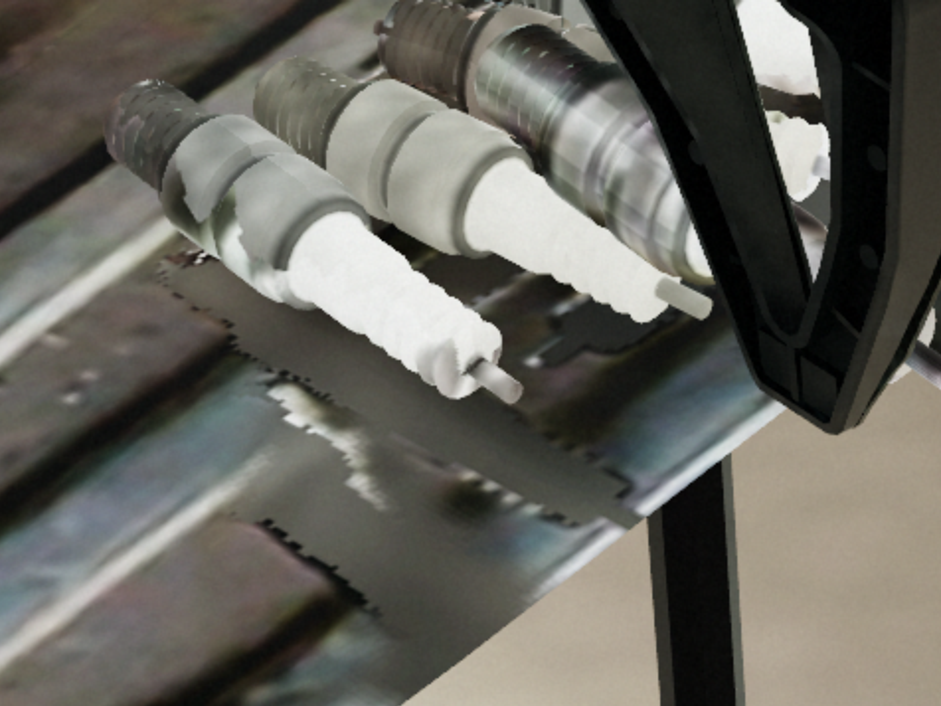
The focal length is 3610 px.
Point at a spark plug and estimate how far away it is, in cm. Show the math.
Position in the image: (309, 254)
Edge pixels: (278, 302), (353, 196)
Size in pixels = √((353 − 278)² + (302 − 196)²) = 130 px
Physical size ≈ 1.7 cm
Distance = focal length × physical size / size in pixels = 3610 × 1.7 / 130 = 47.2 cm
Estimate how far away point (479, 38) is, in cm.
51.1
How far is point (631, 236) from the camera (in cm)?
41.3
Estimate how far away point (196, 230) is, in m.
0.49
